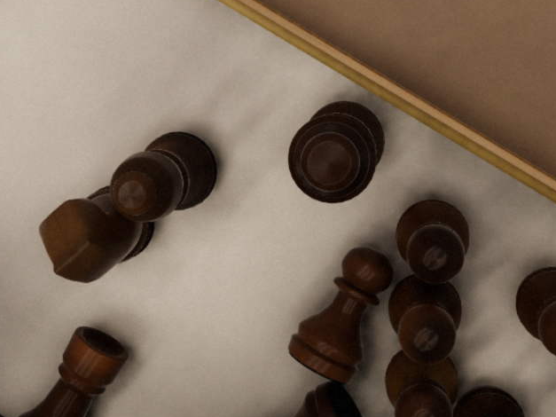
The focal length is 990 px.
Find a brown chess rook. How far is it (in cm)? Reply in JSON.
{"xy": [67, 407], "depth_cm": 21.7}
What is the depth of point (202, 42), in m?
0.225
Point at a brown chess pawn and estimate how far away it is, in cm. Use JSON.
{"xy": [418, 323], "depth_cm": 19.5}
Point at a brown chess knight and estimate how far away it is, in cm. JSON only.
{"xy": [94, 243], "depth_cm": 19.2}
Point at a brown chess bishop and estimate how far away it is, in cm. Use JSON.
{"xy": [190, 171], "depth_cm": 21.2}
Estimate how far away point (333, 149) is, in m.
0.174
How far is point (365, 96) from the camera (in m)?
0.222
